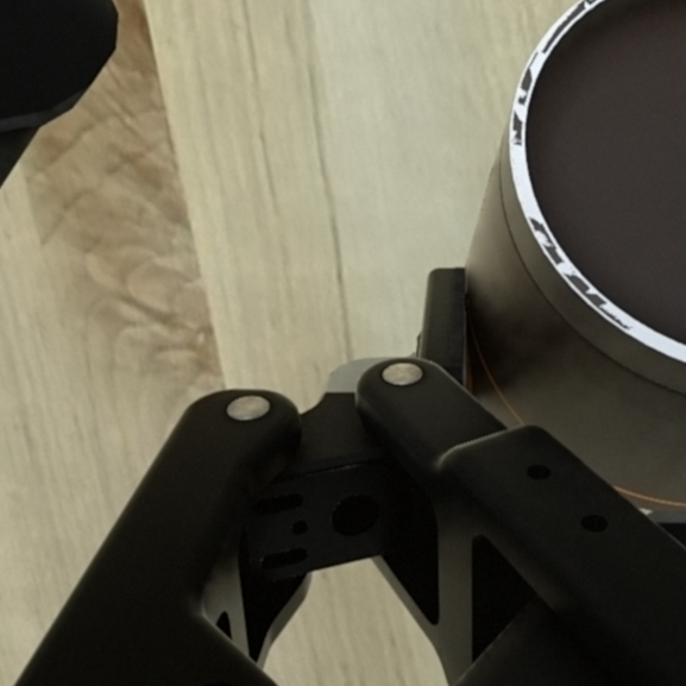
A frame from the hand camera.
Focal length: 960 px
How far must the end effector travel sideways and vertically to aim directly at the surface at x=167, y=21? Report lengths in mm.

113 millimeters left and 33 millimeters up

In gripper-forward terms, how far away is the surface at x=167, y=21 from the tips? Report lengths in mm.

97 millimeters

